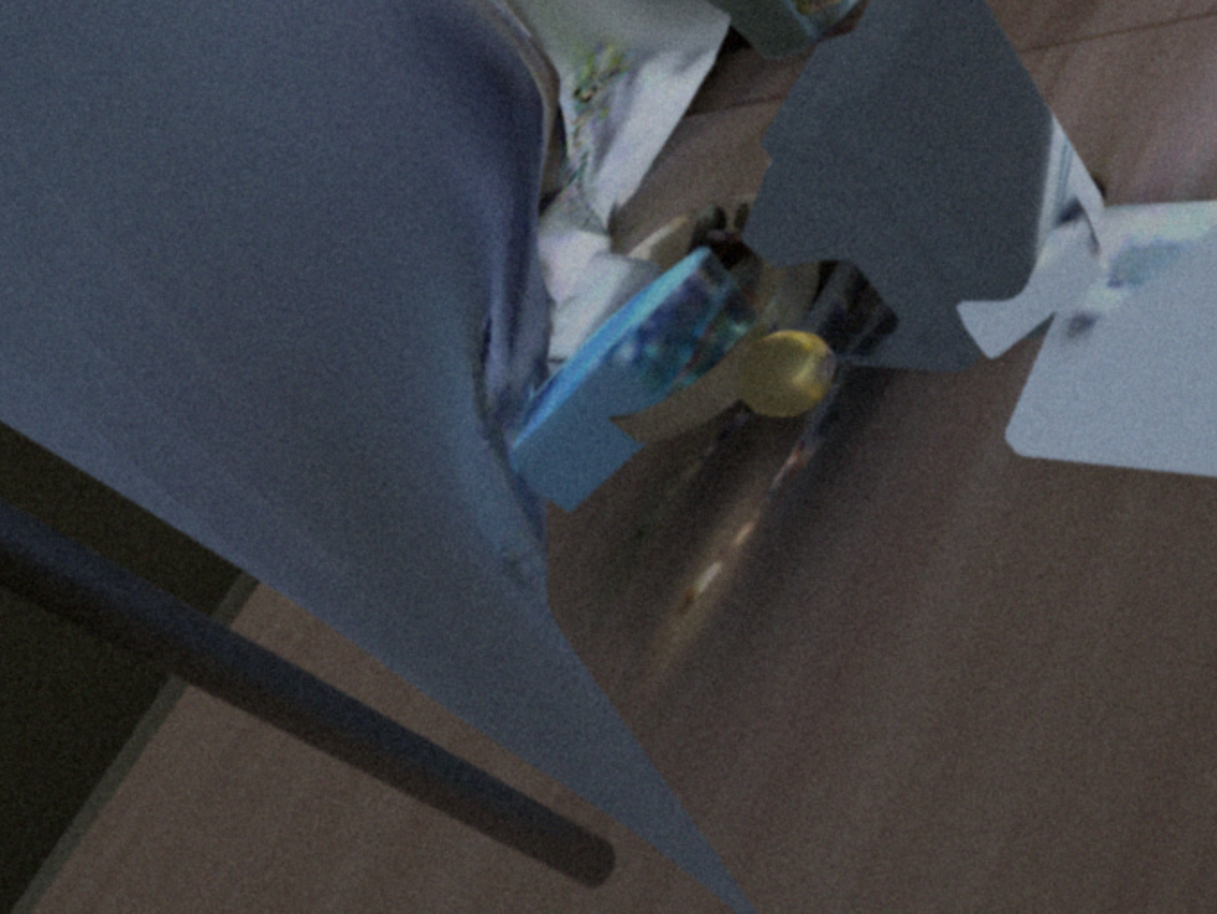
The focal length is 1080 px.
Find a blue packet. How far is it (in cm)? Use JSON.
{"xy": [659, 356], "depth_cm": 64.6}
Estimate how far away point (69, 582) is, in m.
0.33
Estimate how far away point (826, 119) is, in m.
0.45
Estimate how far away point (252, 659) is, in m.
0.37
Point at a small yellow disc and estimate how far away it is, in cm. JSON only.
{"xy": [799, 367], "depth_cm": 56.9}
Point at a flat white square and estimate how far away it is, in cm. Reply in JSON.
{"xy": [1173, 316], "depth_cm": 46.0}
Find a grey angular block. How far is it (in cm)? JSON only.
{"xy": [930, 140], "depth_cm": 44.5}
